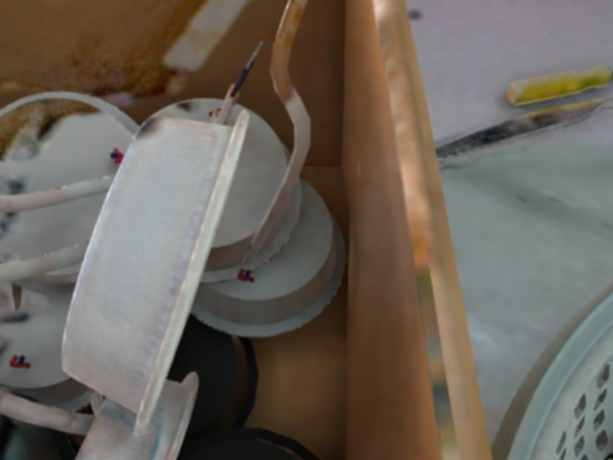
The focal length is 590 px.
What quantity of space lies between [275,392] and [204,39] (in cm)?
14.3

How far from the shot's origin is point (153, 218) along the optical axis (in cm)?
10.0

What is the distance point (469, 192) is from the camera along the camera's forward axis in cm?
29.5

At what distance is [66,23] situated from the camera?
0.208 metres

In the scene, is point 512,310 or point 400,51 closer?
point 400,51

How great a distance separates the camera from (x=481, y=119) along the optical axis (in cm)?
31.6

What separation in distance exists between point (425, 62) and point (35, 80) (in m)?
0.207

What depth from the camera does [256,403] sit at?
240 mm

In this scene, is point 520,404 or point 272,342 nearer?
point 520,404

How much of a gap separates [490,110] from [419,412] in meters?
0.234

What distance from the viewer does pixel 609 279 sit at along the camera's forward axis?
0.273 metres

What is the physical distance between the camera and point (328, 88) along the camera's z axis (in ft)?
0.824

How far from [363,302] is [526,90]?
15.6 centimetres

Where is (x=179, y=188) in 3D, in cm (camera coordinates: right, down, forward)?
(-2.3, -0.7, 10.3)

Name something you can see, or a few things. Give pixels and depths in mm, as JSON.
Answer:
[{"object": "housing", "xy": [147, 284], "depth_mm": 98}]

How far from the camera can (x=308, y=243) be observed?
225 mm

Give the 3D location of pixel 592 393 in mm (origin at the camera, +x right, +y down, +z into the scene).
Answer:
(73, 43, 173)

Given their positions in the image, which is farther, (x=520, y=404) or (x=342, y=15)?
(x=342, y=15)
